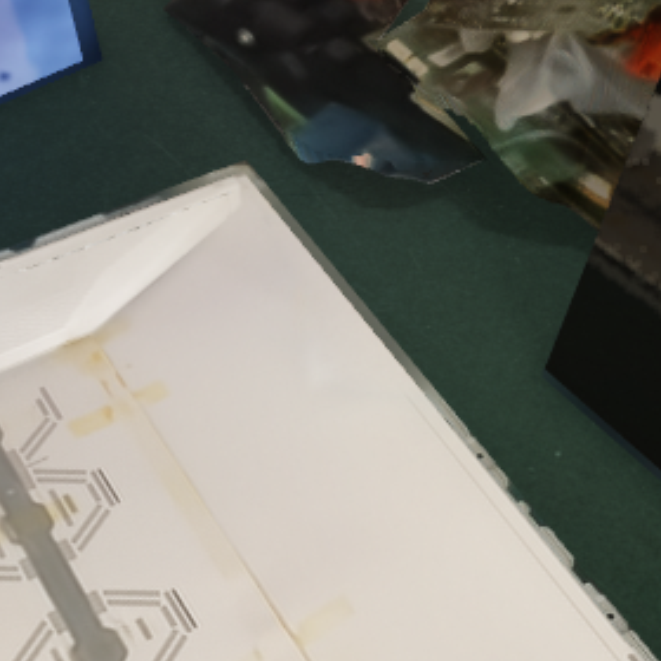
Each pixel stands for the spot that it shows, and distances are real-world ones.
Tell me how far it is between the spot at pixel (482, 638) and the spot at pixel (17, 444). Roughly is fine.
~27 centimetres

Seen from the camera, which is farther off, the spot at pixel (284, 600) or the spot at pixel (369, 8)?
the spot at pixel (369, 8)

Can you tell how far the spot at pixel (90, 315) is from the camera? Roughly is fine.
~89 centimetres

